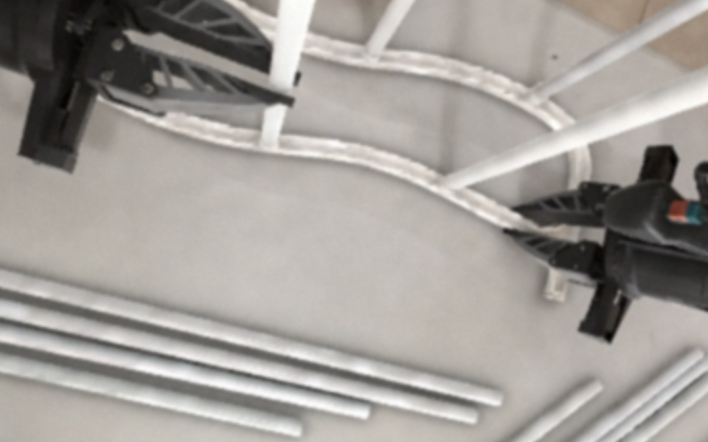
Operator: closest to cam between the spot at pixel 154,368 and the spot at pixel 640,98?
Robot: the spot at pixel 640,98
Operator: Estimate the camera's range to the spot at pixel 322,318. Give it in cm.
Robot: 44.2 cm
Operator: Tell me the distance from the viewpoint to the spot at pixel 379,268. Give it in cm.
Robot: 45.3 cm
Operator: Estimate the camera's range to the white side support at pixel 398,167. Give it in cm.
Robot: 45.5 cm
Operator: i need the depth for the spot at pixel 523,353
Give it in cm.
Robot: 47.1 cm
